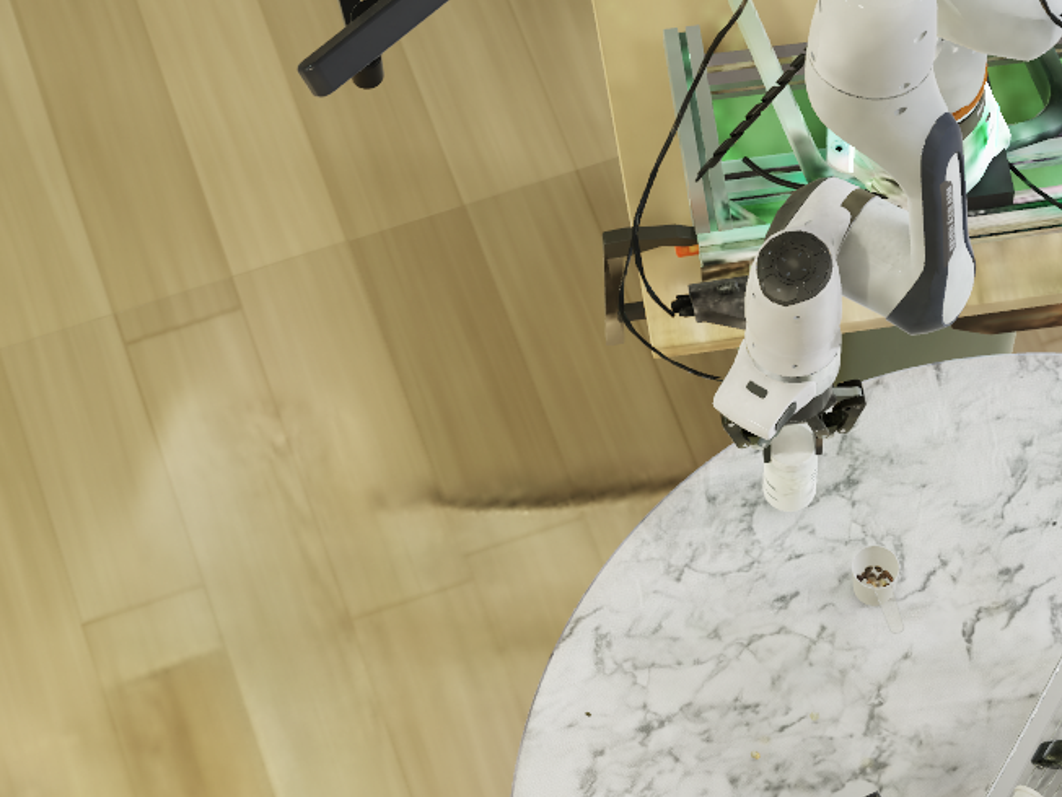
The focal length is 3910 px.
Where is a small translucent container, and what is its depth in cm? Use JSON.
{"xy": [872, 556], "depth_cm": 382.7}
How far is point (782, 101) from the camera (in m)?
3.976
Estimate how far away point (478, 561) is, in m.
4.654
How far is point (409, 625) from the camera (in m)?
4.614
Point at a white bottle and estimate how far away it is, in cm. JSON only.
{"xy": [798, 483], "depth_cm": 379.8}
